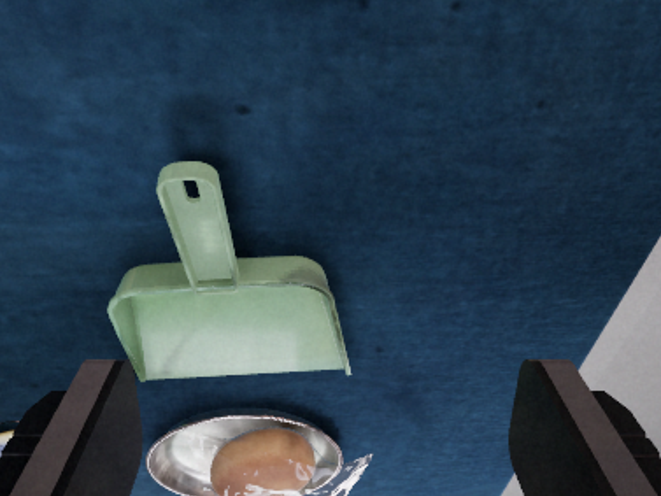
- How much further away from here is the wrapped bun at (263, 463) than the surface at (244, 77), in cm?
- 15.8 cm
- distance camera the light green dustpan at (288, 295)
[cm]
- 34.8 cm
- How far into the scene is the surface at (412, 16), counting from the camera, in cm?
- 24.3 cm
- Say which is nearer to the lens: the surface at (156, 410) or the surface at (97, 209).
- the surface at (97, 209)
